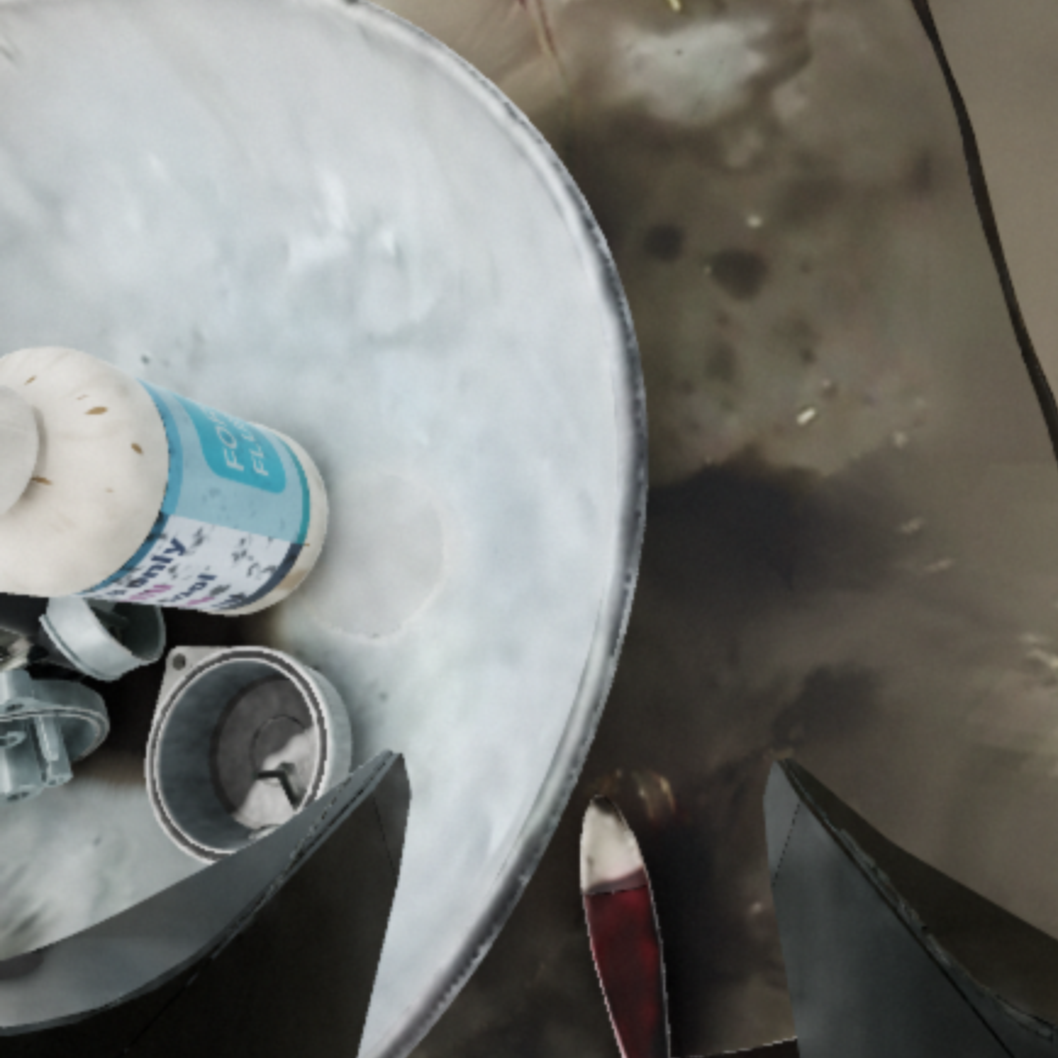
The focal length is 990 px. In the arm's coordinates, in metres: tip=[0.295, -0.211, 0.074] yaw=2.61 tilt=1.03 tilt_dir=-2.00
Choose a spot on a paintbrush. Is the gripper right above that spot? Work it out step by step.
Paintbrush: at (613, 898)
Going straight down, the gripper lands at: (672, 770)
Error right in the image: about -0.012 m
Error up in the image: about -0.031 m
Image right, in the arm's axes = (cos(yaw), sin(yaw)) = (cos(2.61), sin(2.61)) = (-0.862, 0.507)
Image up, in the arm's axes = (-sin(yaw), cos(yaw)) = (-0.507, -0.862)
Move = error right * image right + error up * image up = -0.012 * (-0.862, 0.507) + (-0.031) * (-0.507, -0.862) = (0.026, 0.021) m
Target = tip + move = (0.295, -0.211) + (0.026, 0.021) = (0.321, -0.190) m
Distance to move = sqrt(0.026^2 + 0.021^2) = 0.033 m
Lined up (within 0.02 m)? 0.033 >= 0.02, so no
